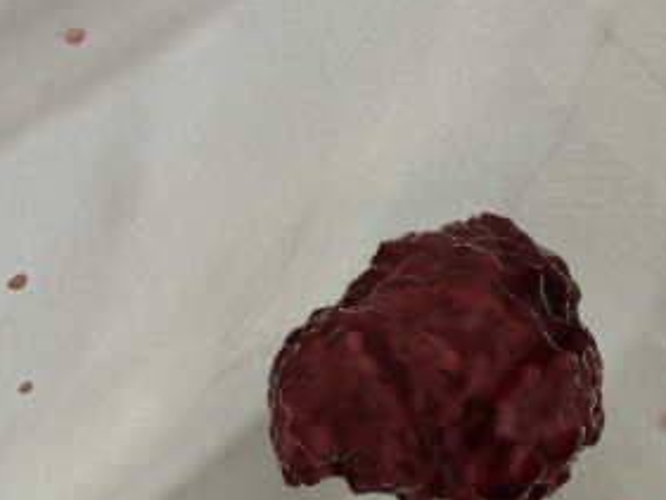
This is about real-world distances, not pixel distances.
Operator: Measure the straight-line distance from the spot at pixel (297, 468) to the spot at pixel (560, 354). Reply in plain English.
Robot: The straight-line distance between the spot at pixel (297, 468) and the spot at pixel (560, 354) is 0.057 metres.
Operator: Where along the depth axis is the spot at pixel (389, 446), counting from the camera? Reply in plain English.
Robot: The camera's distance to the spot at pixel (389, 446) comes out to 0.358 metres.
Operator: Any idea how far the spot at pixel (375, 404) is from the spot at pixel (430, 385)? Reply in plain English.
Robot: A string stretched from the spot at pixel (375, 404) to the spot at pixel (430, 385) would measure 0.011 metres.
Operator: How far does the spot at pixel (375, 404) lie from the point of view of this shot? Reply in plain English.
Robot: The camera's distance to the spot at pixel (375, 404) comes out to 0.356 metres.
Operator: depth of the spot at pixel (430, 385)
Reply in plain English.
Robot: The camera's distance to the spot at pixel (430, 385) comes out to 0.356 metres.
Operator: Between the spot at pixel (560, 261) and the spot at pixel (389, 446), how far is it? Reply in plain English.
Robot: As the crow flies, the spot at pixel (389, 446) to the spot at pixel (560, 261) is 0.057 metres.
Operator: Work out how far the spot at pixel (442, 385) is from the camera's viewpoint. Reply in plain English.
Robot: Looking through the camera, the spot at pixel (442, 385) is about 0.357 metres away.
